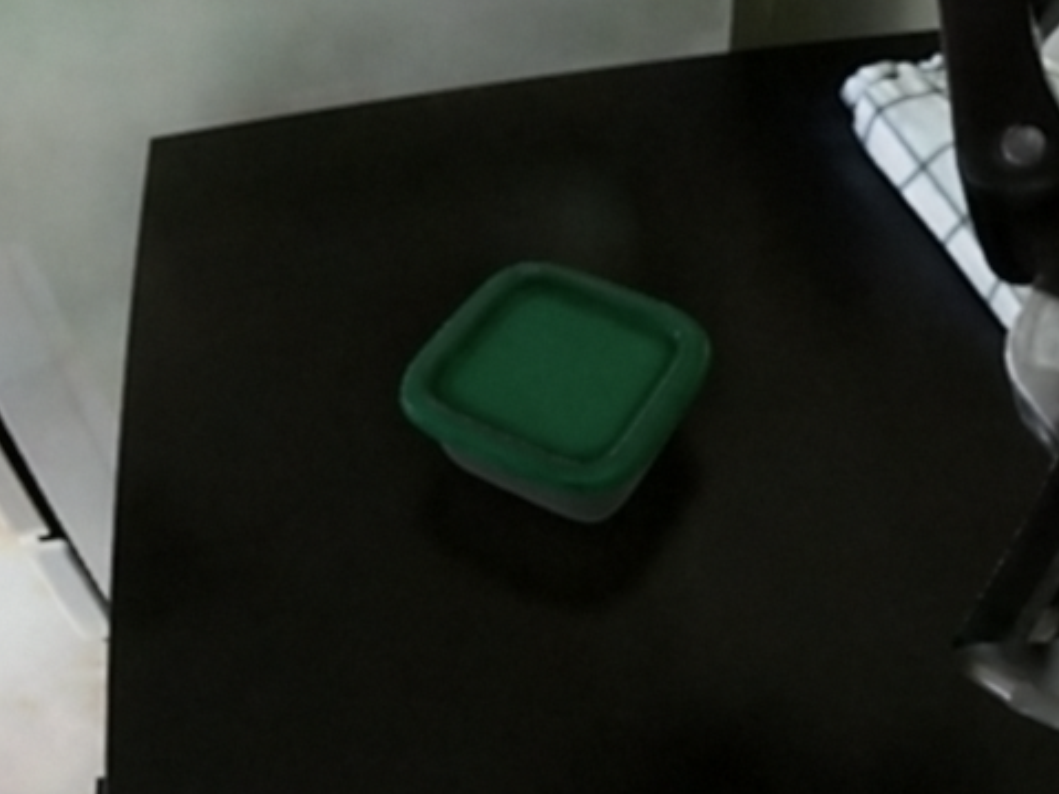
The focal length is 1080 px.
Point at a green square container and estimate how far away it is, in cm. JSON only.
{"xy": [525, 359], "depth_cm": 37.1}
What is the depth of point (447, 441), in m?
0.35
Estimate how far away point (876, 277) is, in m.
0.44
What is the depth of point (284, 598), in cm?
34.4
